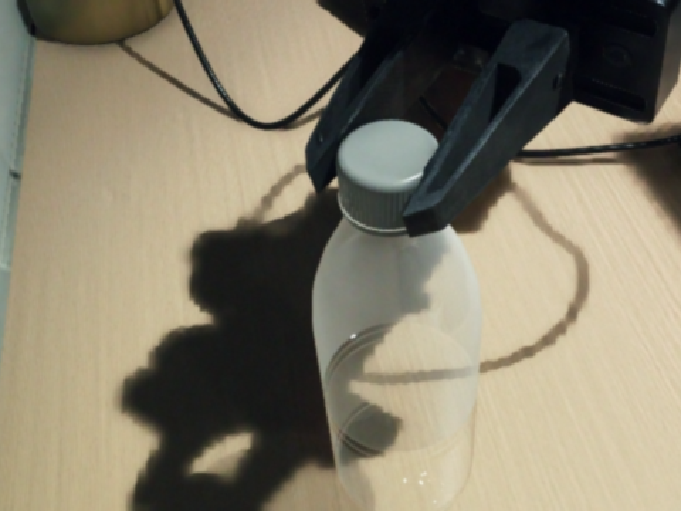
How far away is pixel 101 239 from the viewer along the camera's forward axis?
0.528 meters

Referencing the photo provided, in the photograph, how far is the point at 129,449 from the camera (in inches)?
16.84

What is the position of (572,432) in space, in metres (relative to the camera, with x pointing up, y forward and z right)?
(-0.085, 0.419, 0.112)

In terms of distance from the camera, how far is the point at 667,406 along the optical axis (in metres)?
0.425

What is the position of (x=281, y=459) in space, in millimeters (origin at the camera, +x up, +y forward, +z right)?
(-98, 419, -28)

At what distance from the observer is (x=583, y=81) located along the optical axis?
270 millimetres

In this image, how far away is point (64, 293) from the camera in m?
0.500

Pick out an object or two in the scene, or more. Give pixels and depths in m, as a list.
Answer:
- clear water bottle [386,324]: 0.263 m

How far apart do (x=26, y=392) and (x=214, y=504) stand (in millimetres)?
125

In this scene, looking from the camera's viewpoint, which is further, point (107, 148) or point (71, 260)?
point (107, 148)

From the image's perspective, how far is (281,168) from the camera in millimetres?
562

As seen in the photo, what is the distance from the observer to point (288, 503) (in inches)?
15.87

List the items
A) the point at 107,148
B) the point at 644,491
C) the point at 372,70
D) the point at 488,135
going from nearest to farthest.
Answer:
the point at 488,135 < the point at 372,70 < the point at 644,491 < the point at 107,148

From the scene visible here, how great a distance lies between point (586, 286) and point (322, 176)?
27.2 centimetres

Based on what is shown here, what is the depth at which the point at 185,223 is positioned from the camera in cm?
53.3

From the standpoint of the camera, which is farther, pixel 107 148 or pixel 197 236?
pixel 107 148

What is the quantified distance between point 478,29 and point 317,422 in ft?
0.743

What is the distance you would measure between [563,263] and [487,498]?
15.4 centimetres
